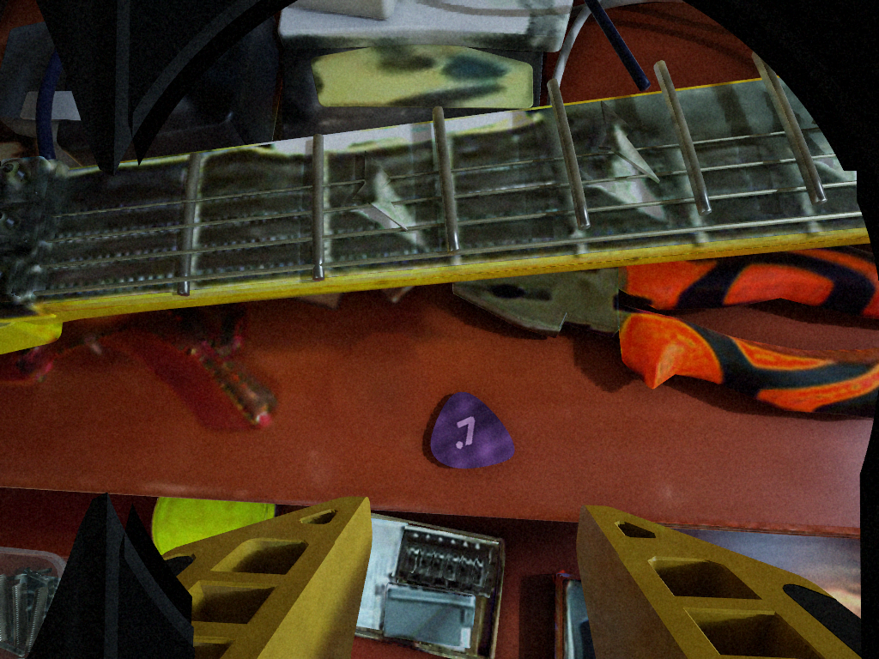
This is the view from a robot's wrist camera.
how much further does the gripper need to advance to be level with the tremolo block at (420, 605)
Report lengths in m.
Approx. 0.165 metres.
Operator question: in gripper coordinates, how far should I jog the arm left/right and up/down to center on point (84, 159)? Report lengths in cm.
To center point (84, 159) on the tool axis, the gripper moves 14.0 centimetres to the left and 6.3 centimetres up.
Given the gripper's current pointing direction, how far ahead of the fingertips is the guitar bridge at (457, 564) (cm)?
The guitar bridge at (457, 564): 18.6 centimetres.
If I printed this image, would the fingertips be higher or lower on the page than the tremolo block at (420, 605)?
In the image, the fingertips appear higher than the tremolo block at (420, 605).
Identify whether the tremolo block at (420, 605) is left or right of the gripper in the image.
For the tremolo block at (420, 605), it's left.
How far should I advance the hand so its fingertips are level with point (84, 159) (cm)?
Around 9.6 centimetres forward.
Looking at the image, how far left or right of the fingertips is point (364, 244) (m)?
0.027 metres to the left or so.
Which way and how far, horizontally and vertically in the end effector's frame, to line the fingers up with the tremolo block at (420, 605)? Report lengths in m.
You'd move 0.032 metres to the left and 0.260 metres down.
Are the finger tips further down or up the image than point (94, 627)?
In the image, the finger tips appear further up.
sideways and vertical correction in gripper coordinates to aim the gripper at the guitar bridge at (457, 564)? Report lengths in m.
The sideways and vertical offset from the gripper's axis to the guitar bridge at (457, 564) is 0.004 metres to the left and 0.239 metres down.
